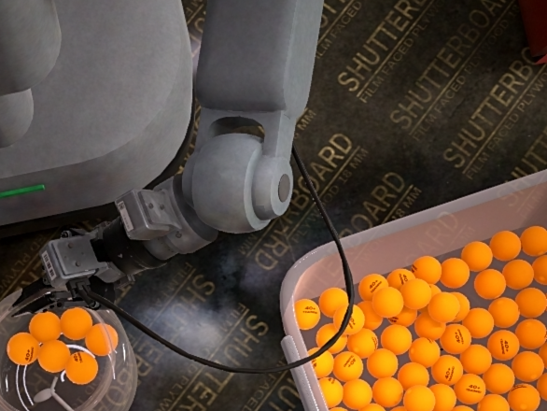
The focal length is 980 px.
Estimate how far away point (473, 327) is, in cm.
132.5
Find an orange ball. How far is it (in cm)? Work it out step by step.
Position in the image: (475, 262)
Edges: (467, 243), (487, 267)
Span in pixels = √((487 - 467)² + (267 - 243)²) = 31 px
Real span ≈ 4.2 cm
Depth = focal length · real span / span in pixels = 980 · 4.2 / 31 = 132.8 cm
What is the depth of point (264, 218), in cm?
92.4
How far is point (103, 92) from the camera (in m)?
1.15
